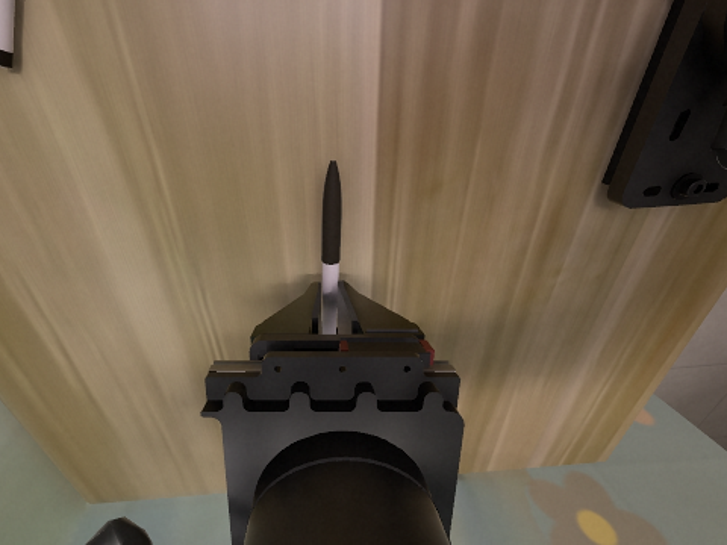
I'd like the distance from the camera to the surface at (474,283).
About 24.4 centimetres.
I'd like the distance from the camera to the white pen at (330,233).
About 16.2 centimetres.
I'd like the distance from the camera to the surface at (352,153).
About 17.9 centimetres.
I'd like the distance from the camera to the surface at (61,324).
About 18.9 centimetres.
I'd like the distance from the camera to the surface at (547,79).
About 18.4 centimetres.
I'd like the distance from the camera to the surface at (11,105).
About 12.8 centimetres.
